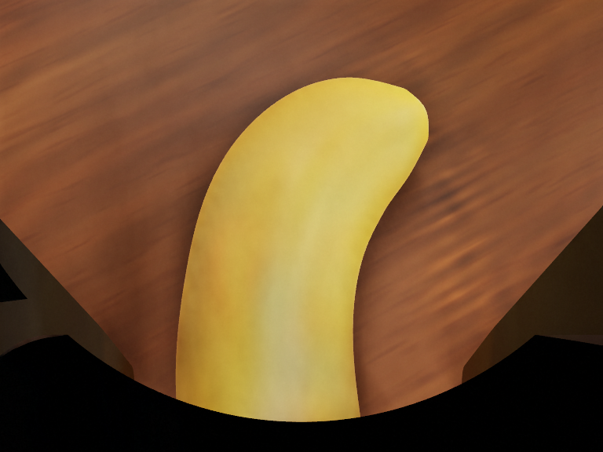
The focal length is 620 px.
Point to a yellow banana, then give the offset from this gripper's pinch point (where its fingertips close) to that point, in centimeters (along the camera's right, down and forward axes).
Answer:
[264,289], offset (-0.5, -1.9, -1.3)

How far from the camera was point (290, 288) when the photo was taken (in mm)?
92

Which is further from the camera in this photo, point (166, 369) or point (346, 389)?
point (166, 369)

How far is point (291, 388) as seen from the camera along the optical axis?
0.088 meters

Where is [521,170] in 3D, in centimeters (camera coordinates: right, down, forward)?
(4.6, -1.1, 12.8)

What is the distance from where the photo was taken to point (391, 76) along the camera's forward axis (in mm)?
133

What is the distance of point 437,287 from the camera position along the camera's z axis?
0.121 metres

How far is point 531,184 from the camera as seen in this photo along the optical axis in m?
0.127

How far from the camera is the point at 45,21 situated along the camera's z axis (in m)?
0.135

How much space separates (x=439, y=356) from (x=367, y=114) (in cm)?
4.9

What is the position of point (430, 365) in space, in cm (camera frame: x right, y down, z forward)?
(2.5, 2.7, 11.7)

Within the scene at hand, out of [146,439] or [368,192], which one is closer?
[146,439]

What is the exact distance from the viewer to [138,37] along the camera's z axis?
5.28 inches

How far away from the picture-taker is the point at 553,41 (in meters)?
0.136

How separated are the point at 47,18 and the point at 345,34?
6.5cm

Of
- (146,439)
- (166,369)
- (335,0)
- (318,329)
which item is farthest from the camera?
(335,0)

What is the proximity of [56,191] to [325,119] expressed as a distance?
60mm
